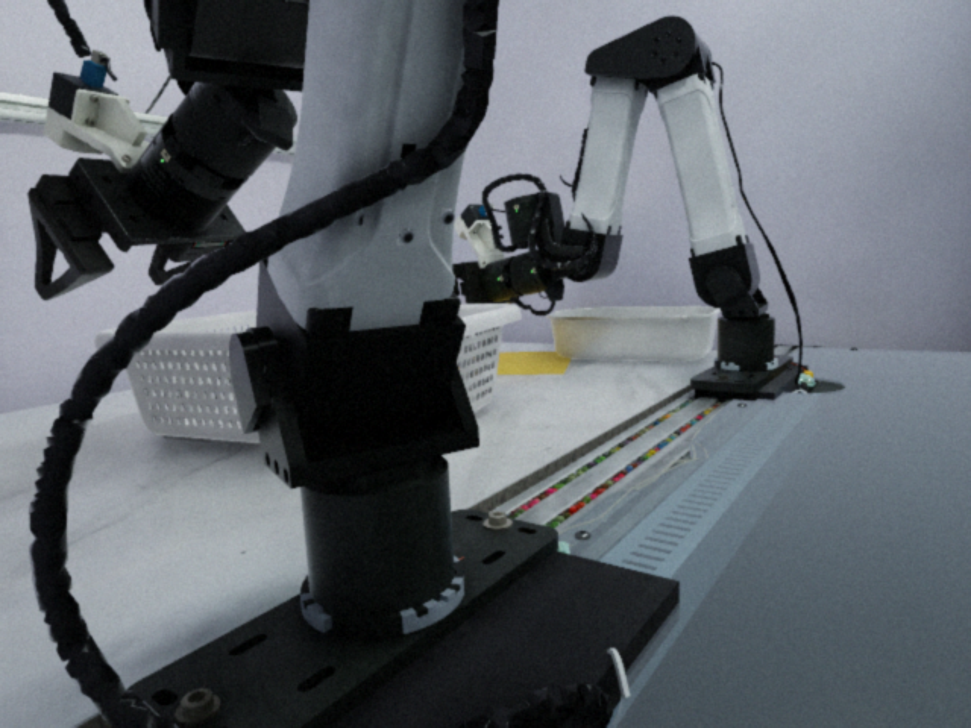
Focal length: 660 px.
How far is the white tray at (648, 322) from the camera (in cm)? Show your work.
Physical span ≈ 23.8 cm
Edge pixels: (552, 333), (714, 333)
Apparent span = 714 − 552 = 162 px
Distance from the camera = focal length × physical span ÷ apparent span = 660 × 23.8 ÷ 162 = 97.0 cm
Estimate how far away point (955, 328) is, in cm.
91.2
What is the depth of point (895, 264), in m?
0.940
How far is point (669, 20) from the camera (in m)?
0.714
